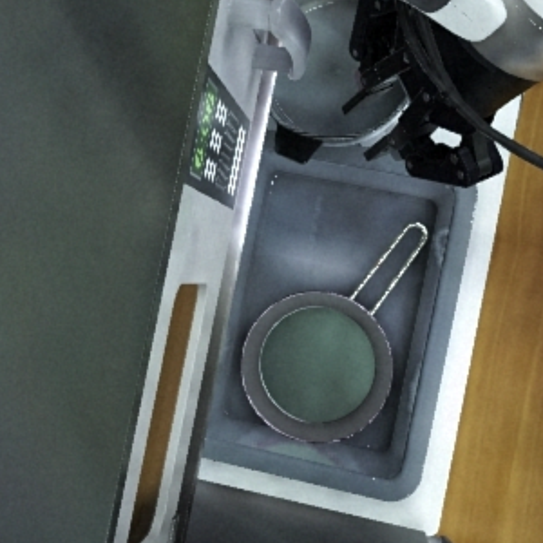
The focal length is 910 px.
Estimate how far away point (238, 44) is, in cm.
41.5
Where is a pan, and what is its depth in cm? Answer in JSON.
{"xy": [323, 357], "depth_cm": 76.1}
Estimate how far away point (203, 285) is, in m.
0.46
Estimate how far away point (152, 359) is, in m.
0.36
